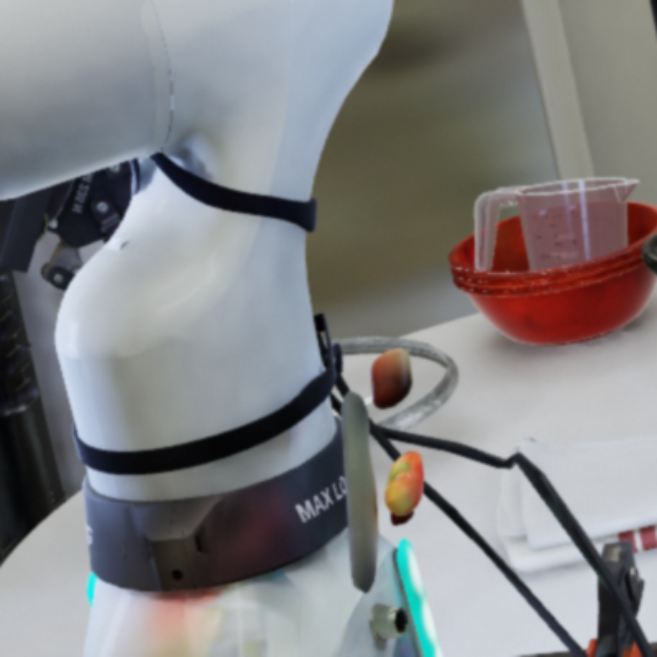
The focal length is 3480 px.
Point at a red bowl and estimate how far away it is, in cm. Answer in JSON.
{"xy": [626, 299], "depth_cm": 250.3}
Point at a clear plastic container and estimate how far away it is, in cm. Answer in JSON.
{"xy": [585, 207], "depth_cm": 249.9}
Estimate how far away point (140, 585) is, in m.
1.48
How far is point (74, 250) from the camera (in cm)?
211.8
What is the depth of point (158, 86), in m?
1.43
